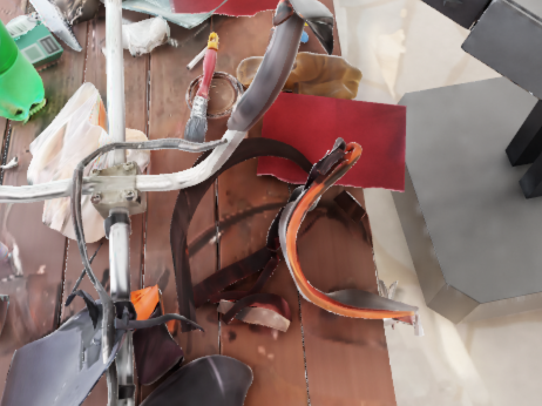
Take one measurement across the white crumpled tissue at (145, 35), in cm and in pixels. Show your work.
True size ~ 5.2 cm
Edge pixels: (142, 21), (150, 51)
Size in the image = sqrt((150 - 142)**2 + (51 - 21)**2) = 31 px
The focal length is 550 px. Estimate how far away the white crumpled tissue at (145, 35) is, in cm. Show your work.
Depth = focal length * true size / size in the image = 550 * 5.2 / 31 = 92.3 cm
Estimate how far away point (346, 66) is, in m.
0.91
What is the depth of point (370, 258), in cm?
77.9
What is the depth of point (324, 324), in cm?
74.0
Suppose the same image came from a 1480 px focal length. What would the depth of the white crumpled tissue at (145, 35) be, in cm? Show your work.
Depth = focal length * true size / size in the image = 1480 * 5.2 / 31 = 248.3 cm
